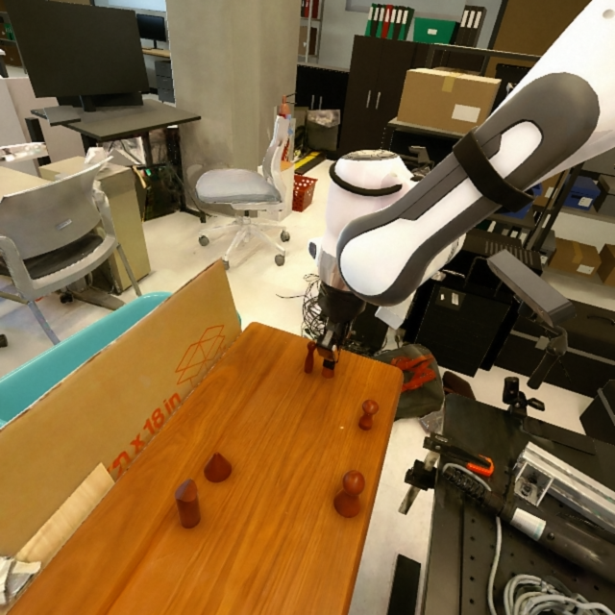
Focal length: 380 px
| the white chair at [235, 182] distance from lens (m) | 2.36 |
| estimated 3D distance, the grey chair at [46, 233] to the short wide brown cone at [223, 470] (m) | 1.28 |
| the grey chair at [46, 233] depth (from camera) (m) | 1.39 |
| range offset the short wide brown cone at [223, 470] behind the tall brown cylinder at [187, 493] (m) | 0.09 |
